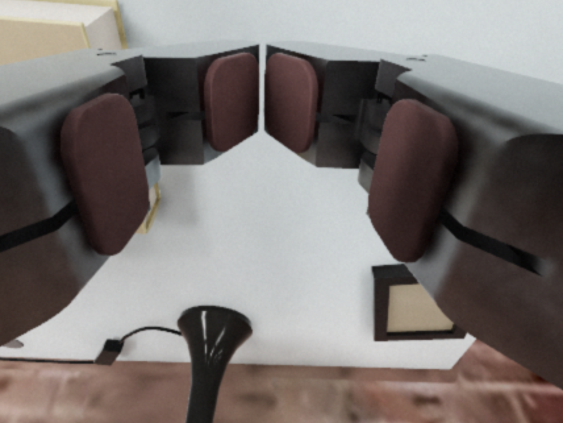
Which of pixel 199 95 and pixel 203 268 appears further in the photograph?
pixel 203 268

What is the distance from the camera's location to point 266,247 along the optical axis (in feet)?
1.090

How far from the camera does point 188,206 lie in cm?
29.1

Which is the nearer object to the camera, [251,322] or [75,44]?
[75,44]

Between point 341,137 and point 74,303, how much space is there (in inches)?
18.70

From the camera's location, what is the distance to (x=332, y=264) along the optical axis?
0.351m

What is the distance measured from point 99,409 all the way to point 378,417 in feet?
1.470

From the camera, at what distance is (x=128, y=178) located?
0.066 meters

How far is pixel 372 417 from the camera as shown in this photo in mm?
513

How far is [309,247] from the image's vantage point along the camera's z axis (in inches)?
13.01

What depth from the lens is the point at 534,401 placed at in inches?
20.39

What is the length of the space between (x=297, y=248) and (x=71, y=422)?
1.677ft

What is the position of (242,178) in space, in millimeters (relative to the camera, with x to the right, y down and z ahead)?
(-33, -27, 266)

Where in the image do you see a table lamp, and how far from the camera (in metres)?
(216, 347), 0.414 metres

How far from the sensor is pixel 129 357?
57.6 cm

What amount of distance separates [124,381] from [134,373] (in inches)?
0.78

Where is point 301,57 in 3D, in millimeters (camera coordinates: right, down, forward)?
(6, -47, 99)
